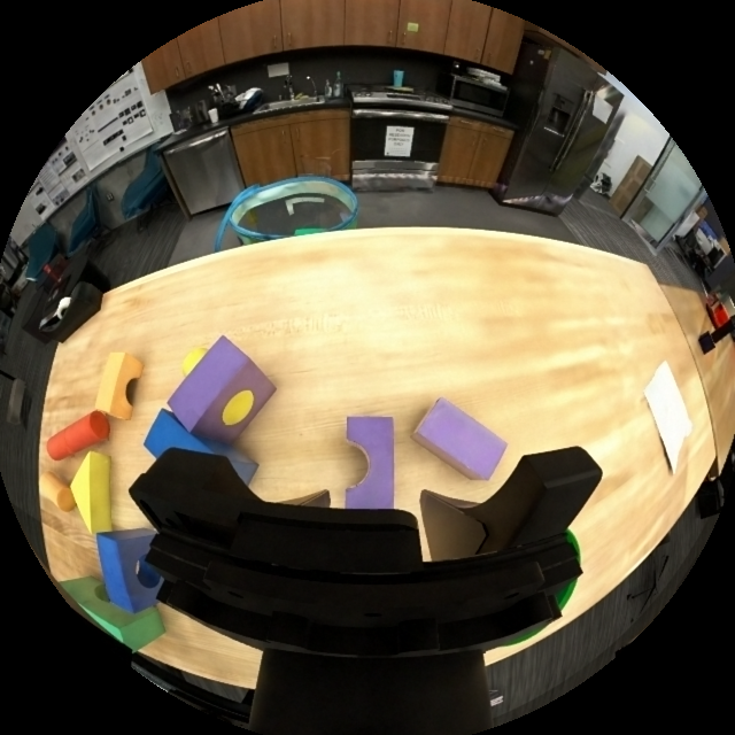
Check which of the red cylinder at pixel column 87, row 436 and the surface at column 614, row 448 is farther from the camera.
the surface at column 614, row 448
What's the z-distance of the surface at column 379, row 389 from the camera?
25.7 cm
Is the black tape dispenser at pixel column 90, row 306 nearer to the camera than the yellow triangular block at pixel column 92, row 471, or the other way round?
the yellow triangular block
depth of the light orange arch block at pixel column 111, row 376
20.8 cm
distance from camera to the white paper sheet at pixel column 662, row 403?
25.4 cm
What's the distance to the surface at column 451, row 289 from the camera position?
31.0 cm
Give the depth of the surface at column 165, row 439 relative to the camera.
15.6 cm
closest to cam between the purple arch block at pixel column 378, row 435 and the surface at column 147, row 401?
the purple arch block at pixel column 378, row 435
